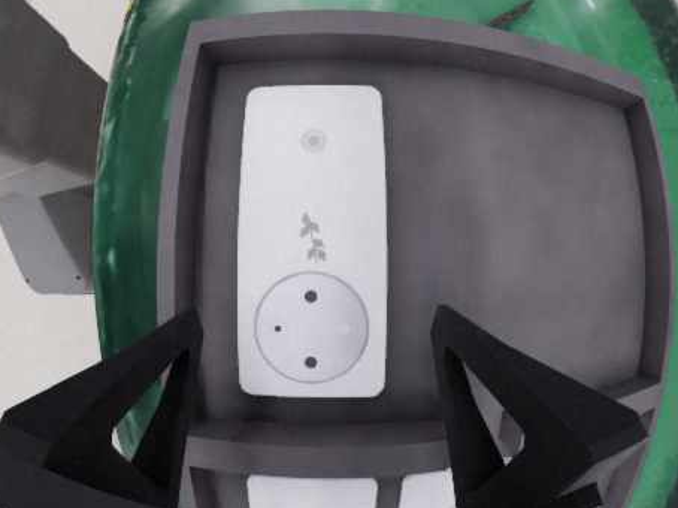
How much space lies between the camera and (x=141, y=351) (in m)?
0.072

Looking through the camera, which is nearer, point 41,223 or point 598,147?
point 598,147

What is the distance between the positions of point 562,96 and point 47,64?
50.7 cm

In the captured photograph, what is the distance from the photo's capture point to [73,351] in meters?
0.853

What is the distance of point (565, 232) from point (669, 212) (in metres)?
0.094

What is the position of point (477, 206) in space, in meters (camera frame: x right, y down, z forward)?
(0.072, -0.024, 0.162)

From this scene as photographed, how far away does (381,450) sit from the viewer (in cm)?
13.1

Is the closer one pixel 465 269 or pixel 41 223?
pixel 465 269

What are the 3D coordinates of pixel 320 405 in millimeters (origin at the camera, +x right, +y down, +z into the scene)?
(-9, 76, 154)

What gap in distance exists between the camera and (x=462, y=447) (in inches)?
3.31

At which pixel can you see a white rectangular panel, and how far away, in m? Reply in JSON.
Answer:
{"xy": [285, 263], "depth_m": 0.154}

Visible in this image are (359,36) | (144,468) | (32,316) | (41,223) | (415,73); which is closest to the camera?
(144,468)

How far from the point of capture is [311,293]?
0.152m

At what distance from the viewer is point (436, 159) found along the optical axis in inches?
6.41

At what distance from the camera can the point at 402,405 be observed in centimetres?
15.6

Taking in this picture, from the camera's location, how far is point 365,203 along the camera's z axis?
0.516ft

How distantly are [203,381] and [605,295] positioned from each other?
0.795 feet

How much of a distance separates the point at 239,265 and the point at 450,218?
0.107 m
